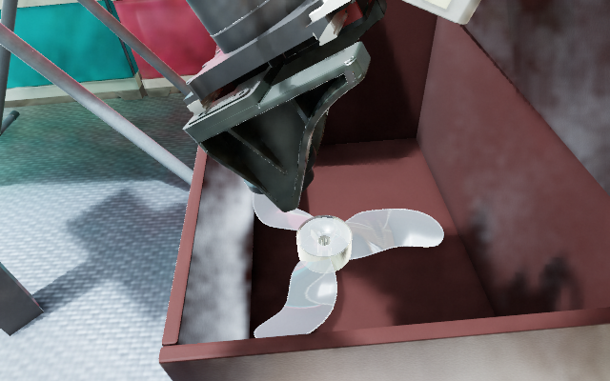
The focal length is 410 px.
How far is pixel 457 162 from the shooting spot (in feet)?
2.219

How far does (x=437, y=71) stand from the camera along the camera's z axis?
0.733 m

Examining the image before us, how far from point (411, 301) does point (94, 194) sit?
0.654m

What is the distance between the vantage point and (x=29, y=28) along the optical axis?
3.202 ft

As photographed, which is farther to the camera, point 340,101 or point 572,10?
point 340,101

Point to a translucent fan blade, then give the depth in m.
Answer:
[320, 260], 0.627 m

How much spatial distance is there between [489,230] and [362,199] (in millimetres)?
246

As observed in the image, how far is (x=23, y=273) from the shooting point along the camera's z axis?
0.702 m

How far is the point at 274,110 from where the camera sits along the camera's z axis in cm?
21.2

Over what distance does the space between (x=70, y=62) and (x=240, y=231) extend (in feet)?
2.560

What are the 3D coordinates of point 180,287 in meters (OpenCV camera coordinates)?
(-0.093, 0.073, 0.306)

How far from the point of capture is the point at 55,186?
0.870 meters

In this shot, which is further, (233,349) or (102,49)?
(102,49)

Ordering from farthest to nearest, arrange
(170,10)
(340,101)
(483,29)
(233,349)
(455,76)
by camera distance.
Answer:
(170,10), (340,101), (455,76), (483,29), (233,349)

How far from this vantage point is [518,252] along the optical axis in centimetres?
50.7

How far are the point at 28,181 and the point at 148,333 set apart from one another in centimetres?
51.9

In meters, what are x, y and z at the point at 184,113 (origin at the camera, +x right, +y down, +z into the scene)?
(-0.310, -0.197, 1.051)

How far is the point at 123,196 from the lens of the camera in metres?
0.832
